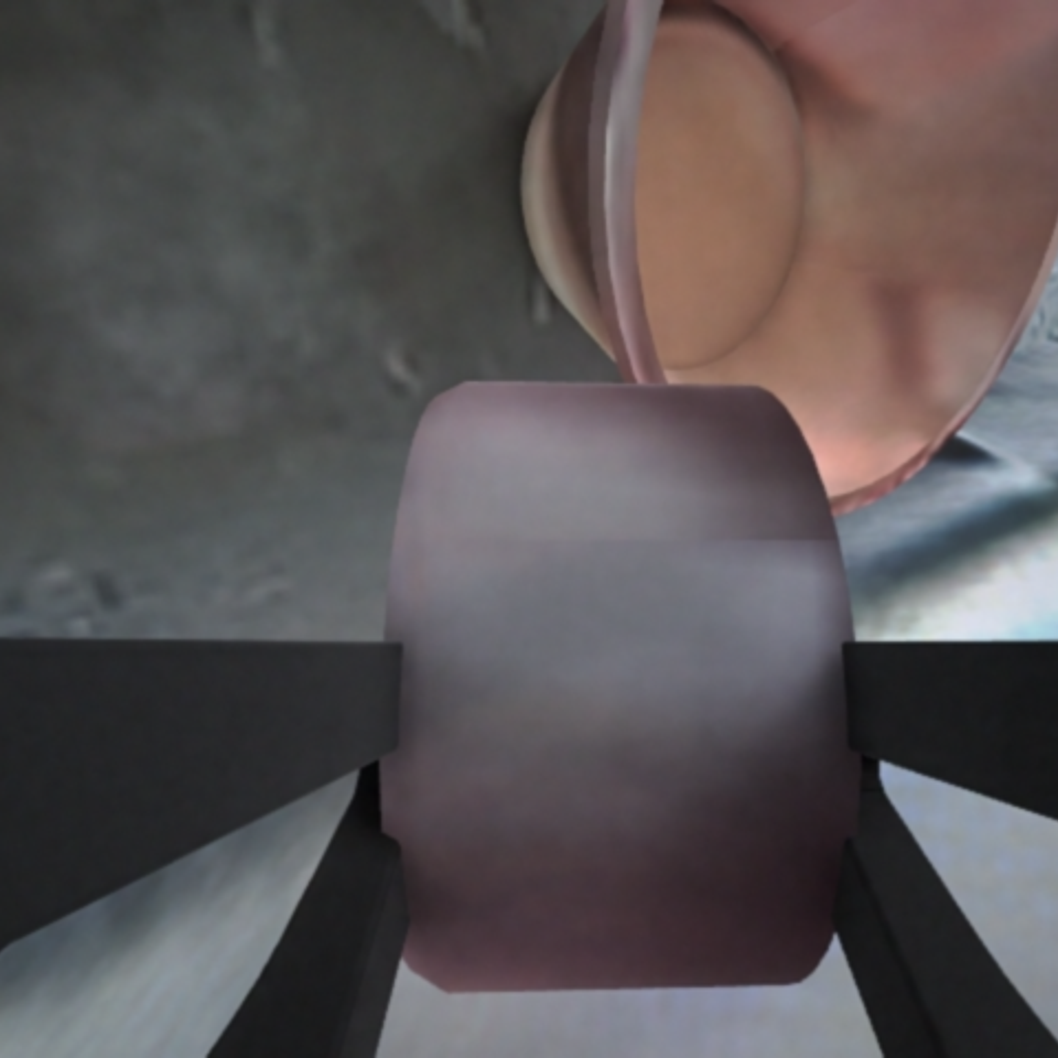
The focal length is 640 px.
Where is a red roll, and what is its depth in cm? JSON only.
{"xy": [607, 706], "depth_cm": 5.8}
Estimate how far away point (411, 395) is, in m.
0.346
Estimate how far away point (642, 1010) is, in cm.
21.8
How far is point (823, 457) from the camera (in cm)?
31.3
